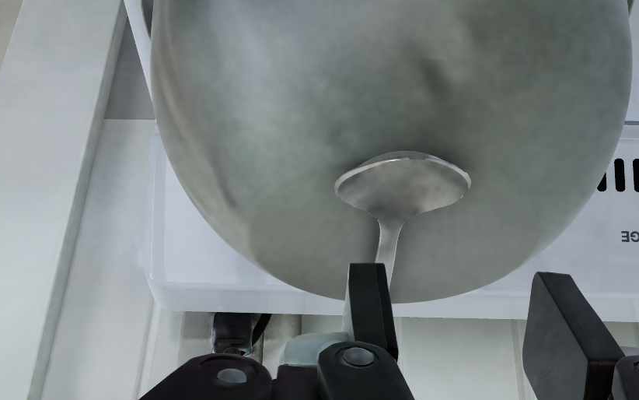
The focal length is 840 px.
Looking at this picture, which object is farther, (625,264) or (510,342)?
(510,342)

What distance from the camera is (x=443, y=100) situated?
0.264m

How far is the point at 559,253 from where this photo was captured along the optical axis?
19.26 inches

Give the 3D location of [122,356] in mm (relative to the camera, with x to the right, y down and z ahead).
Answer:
(-133, 105, 569)

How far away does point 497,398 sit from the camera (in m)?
0.547

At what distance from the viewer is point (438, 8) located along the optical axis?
261 mm

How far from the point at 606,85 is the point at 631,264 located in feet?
0.732

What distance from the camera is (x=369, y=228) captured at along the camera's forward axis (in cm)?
30.7

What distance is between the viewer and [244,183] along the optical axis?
0.960 ft

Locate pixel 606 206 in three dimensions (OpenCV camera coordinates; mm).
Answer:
(168, 4, 493)

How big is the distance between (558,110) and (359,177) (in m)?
0.071

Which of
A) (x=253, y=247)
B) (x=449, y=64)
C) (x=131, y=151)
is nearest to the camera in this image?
(x=449, y=64)

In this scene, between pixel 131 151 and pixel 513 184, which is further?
pixel 131 151

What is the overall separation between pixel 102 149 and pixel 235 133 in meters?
0.410

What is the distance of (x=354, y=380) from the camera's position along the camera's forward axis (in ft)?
0.394

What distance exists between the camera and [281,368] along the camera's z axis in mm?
132

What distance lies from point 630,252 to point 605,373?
14.84 inches
